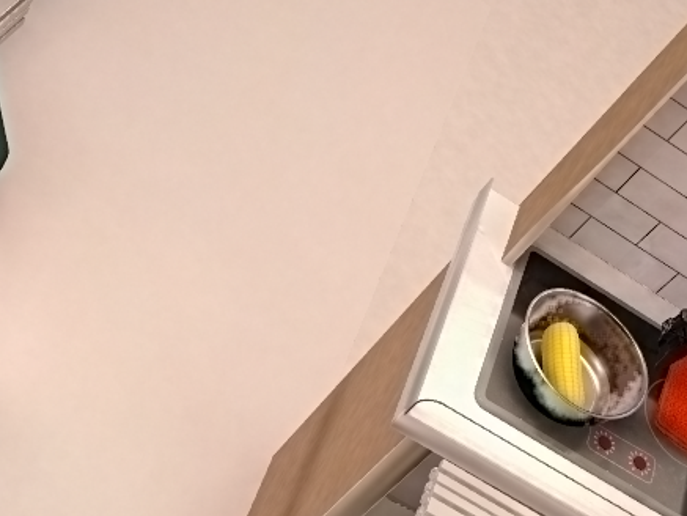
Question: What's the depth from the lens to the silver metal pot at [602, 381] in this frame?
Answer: It's about 116.4 centimeters away.

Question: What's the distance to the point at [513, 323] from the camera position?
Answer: Its depth is about 116.3 centimeters.

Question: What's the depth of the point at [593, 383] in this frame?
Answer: Looks like 116.4 centimeters.

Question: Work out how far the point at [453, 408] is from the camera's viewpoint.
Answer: Estimated at 108.7 centimeters.

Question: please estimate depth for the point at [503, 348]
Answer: 114.2 centimeters from the camera.

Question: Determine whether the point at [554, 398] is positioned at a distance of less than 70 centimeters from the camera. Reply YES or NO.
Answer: NO.

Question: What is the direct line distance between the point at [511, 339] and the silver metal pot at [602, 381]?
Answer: roughly 8.9 centimeters

